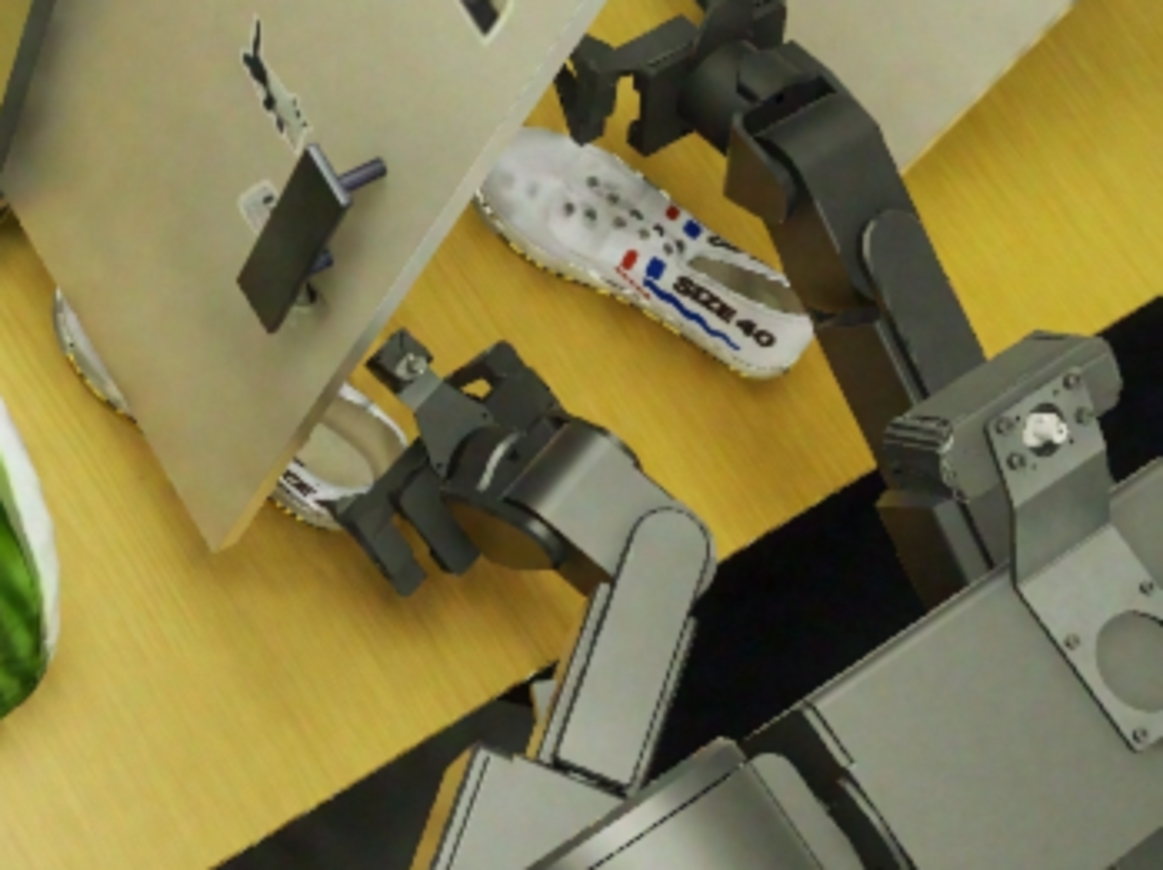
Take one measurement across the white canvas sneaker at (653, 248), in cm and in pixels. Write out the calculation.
True span: about 7.4 cm
Edges: (621, 303), (679, 205)
Span in pixels = sqrt((679 - 621)^2 + (303 - 205)^2) = 114 px
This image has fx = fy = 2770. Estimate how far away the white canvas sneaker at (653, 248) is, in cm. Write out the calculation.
Depth = focal length * true span / span in pixels = 2770 * 7.4 / 114 = 179.8 cm
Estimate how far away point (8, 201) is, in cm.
161.2
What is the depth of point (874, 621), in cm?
261.3
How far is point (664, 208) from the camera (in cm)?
181.6
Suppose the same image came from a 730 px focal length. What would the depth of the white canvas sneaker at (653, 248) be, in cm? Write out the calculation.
Depth = focal length * true span / span in pixels = 730 * 7.4 / 114 = 47.4 cm
